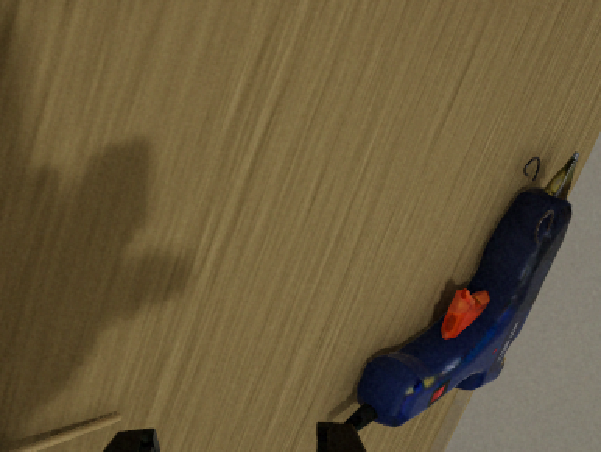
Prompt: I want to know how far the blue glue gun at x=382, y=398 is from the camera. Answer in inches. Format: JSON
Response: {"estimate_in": 16.9}

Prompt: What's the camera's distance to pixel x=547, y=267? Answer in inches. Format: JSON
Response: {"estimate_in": 18.9}

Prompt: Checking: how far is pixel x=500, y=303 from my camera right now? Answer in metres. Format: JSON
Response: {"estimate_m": 0.474}

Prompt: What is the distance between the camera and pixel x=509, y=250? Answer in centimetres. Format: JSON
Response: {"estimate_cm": 46.8}

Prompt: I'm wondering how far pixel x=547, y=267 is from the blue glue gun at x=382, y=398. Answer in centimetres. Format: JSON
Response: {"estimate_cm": 12.0}

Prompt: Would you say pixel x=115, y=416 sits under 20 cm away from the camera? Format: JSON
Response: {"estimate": false}

